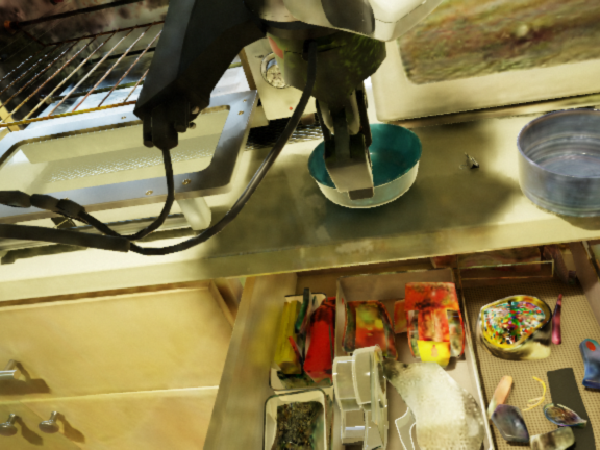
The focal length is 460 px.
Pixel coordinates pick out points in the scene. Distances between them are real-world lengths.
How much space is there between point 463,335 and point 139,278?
1.174 ft

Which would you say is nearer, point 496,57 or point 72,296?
point 496,57

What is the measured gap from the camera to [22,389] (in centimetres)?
70.0

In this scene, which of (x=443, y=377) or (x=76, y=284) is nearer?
(x=443, y=377)

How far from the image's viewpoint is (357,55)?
0.27 m

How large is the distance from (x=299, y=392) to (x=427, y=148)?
30.5 cm

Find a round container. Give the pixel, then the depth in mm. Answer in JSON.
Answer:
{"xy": [597, 181], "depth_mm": 343}

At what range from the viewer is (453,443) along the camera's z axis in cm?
44.1

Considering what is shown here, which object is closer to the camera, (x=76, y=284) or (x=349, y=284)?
(x=76, y=284)

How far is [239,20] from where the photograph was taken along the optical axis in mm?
261

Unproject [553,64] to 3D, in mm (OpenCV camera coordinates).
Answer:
(263, -167, 457)

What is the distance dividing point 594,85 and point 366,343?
0.37 meters

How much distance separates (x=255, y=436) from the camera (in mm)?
472

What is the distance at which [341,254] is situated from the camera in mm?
447

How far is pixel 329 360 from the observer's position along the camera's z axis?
0.53 metres

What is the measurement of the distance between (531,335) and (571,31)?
1.028ft

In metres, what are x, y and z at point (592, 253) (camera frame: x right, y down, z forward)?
(0.352, 0.034, 0.527)

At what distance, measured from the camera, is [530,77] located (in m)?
0.47
